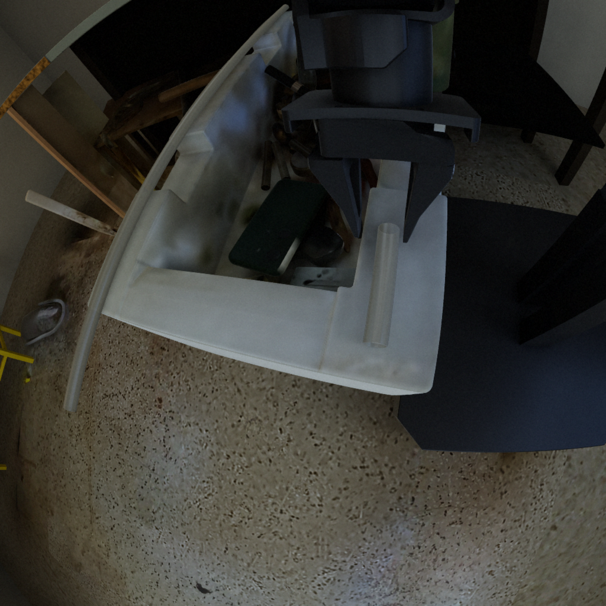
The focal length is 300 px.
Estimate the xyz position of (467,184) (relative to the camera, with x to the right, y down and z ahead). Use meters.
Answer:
(0.611, -0.439, 0.934)

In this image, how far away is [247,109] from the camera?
1.366 ft

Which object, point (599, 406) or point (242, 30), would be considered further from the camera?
point (242, 30)

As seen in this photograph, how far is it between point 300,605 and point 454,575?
49.3 cm

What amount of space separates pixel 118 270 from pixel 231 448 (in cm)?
74.6

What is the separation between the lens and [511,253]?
586mm

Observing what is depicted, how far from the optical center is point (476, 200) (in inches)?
25.60

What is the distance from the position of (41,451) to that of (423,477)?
1.84 metres

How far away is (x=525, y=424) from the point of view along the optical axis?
46.7cm

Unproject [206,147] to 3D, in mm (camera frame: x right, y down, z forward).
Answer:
(-135, -219, 365)

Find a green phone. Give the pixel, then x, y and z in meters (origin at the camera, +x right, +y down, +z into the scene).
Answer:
(270,251), at (-0.040, -0.063, 0.363)

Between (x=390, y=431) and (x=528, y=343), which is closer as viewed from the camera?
(x=528, y=343)

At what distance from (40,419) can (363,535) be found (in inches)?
66.54

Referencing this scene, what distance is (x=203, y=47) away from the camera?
0.90 m

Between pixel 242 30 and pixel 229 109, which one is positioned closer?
pixel 229 109

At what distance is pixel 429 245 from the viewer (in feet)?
0.68

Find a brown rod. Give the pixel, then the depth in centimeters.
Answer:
[268, 158], 46.8 centimeters

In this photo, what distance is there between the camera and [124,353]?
3.510 feet

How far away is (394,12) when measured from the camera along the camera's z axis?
7.8cm

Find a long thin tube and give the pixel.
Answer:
(96, 304)
